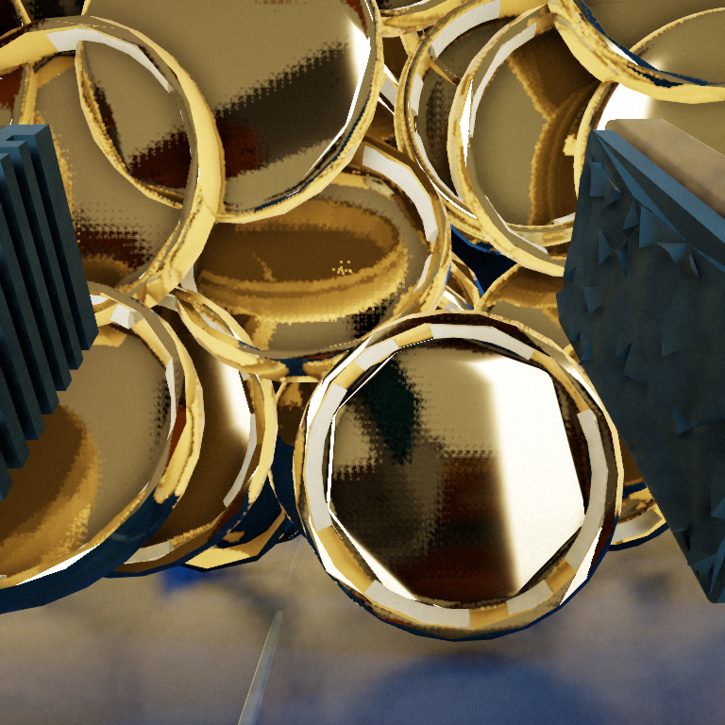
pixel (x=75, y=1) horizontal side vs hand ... left
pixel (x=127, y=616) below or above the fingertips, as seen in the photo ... below
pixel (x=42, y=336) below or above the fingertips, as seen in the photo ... below
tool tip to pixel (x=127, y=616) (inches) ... 6
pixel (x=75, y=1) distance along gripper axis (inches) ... 4
